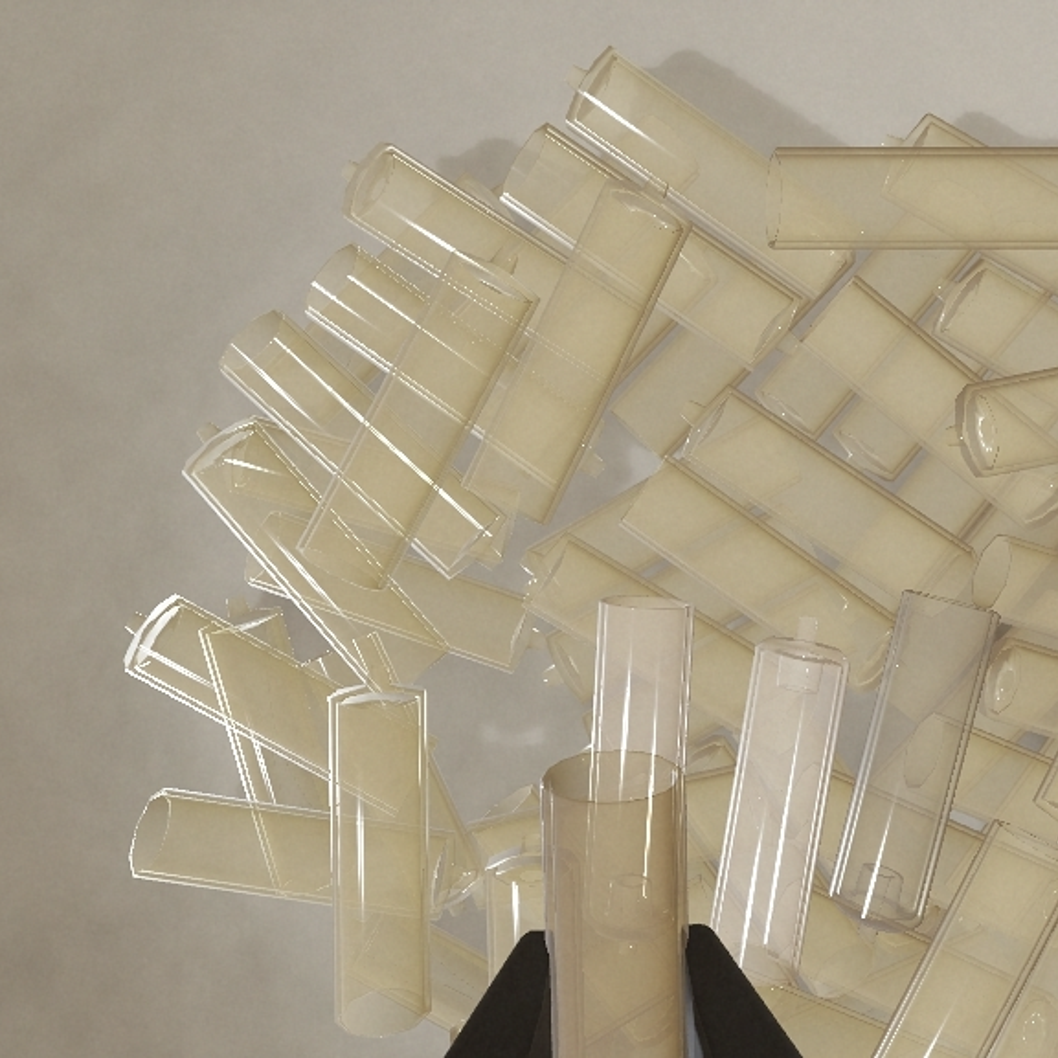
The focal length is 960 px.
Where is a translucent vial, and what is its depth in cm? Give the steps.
Position in the image: (368, 884)
Endpoints: (377, 665), (384, 1037)
Size in the image = √((384 − 377)² + (1037 − 665)²) = 372 px
Real size ≈ 5.4 cm
Depth = focal length × real size / size in the image = 960 × 5.4 / 372 = 13.9 cm
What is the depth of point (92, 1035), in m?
0.156
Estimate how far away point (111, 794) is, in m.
0.164
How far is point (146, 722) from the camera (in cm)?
16.8
